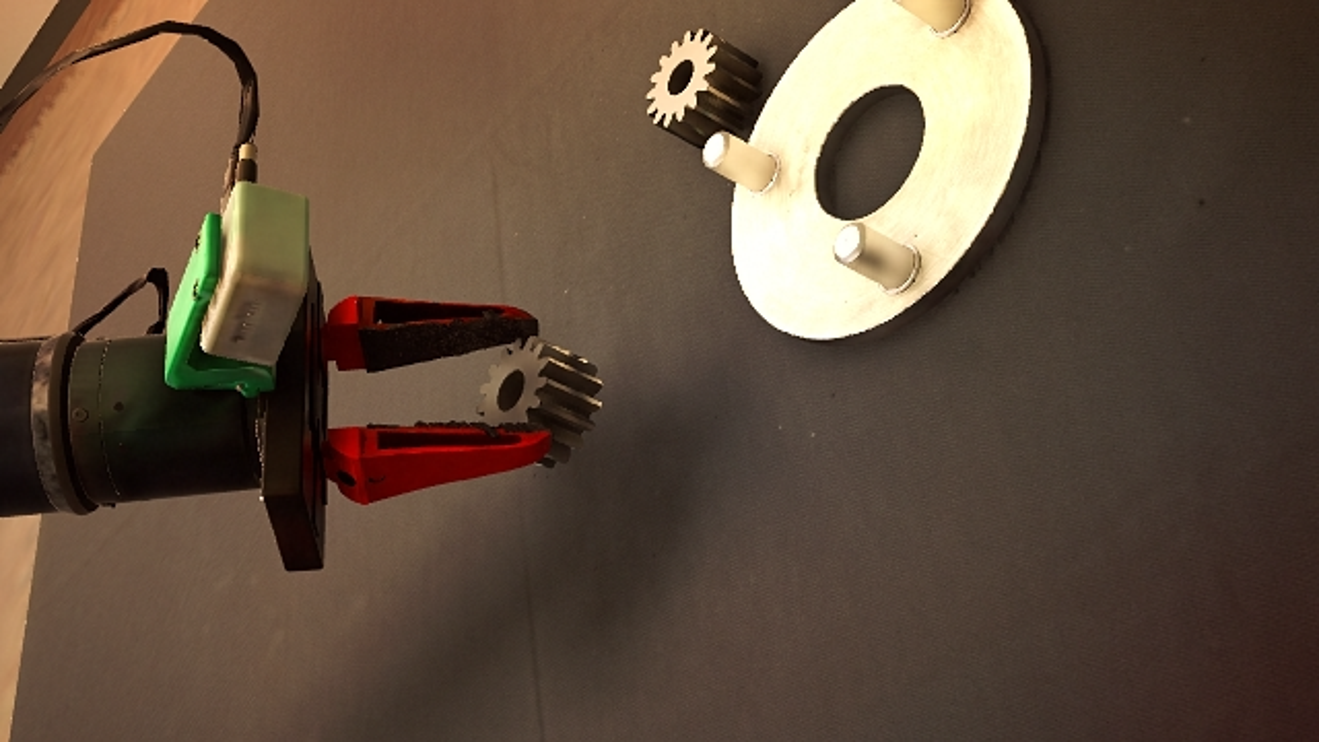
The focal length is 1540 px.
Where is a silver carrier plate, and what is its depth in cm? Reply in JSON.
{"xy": [773, 233], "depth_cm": 56.0}
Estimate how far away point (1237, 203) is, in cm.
42.0
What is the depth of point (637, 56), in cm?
69.0
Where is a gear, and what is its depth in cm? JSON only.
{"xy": [701, 83], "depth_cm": 59.6}
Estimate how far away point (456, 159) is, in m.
0.797
